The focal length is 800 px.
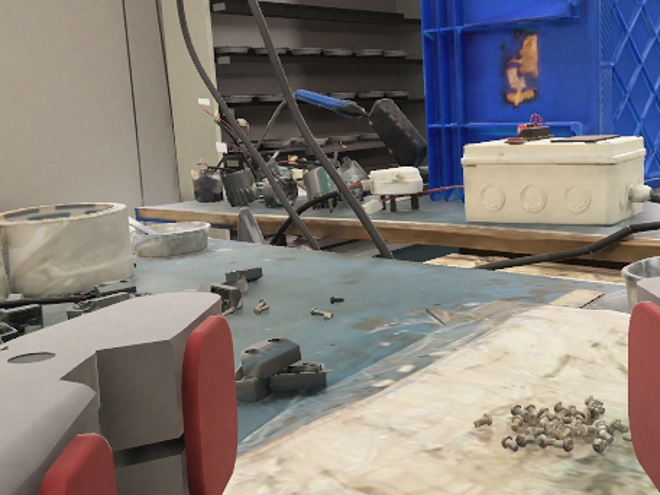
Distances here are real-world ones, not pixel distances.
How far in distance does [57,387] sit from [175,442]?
40 millimetres

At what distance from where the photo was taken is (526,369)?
325 mm

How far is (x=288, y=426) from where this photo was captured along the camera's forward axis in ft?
0.975

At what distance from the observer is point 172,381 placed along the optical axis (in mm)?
126

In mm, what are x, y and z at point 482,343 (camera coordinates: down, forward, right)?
(44, 359, 69)

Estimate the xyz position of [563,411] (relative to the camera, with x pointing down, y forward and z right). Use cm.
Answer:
(5.8, 27.4, 8.2)

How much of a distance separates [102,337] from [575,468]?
16.8 cm

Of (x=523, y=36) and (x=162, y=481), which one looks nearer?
(x=162, y=481)

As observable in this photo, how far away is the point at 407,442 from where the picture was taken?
0.270 m

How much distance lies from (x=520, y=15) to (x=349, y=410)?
0.710m

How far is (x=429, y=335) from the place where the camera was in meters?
0.402

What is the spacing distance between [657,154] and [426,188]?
30.9 centimetres

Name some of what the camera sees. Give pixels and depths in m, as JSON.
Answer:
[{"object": "black cable", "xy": [601, 245], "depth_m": 0.679}, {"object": "grey clamp block", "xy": [271, 352], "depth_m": 0.334}, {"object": "white electrical component", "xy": [382, 180], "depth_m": 0.917}, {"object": "white controller box", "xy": [527, 161], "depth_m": 0.765}]

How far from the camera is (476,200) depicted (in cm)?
80.7

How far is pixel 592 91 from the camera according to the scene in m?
0.845

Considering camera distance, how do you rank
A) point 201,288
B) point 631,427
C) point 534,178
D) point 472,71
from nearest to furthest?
point 631,427, point 201,288, point 534,178, point 472,71

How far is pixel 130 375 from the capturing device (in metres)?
0.123

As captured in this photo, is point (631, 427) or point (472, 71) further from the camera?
point (472, 71)
